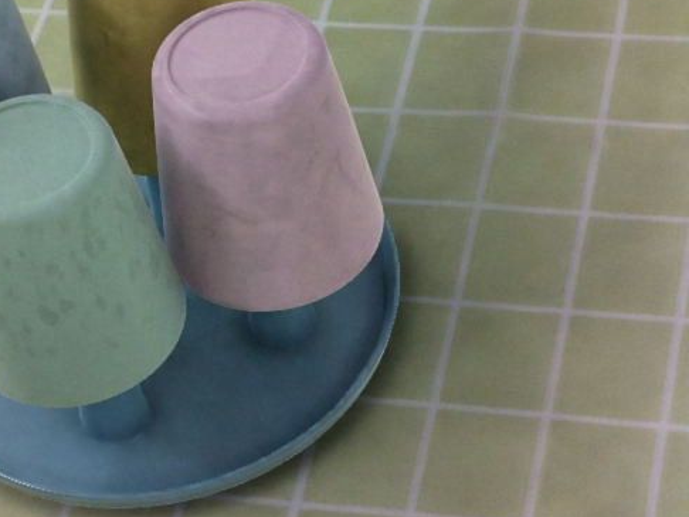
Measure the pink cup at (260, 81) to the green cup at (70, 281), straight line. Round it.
Around 9 cm, point to point.
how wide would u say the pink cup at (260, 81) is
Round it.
Looks like 7 cm.
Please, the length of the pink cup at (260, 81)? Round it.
That's around 10 cm.
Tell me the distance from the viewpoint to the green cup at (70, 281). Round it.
Depth: 81 cm.
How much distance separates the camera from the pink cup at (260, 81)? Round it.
The pink cup at (260, 81) sits about 81 cm away.
